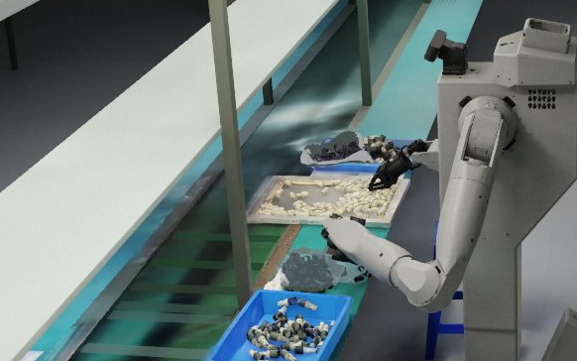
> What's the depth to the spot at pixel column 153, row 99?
Estimated at 367cm.
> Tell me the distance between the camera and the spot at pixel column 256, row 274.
The camera is 383cm from the spot at pixel column 256, row 274.
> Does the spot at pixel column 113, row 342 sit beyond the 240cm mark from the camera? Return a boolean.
true
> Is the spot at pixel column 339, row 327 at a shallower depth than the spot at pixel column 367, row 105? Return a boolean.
true
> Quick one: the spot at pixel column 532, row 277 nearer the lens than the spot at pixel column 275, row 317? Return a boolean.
false
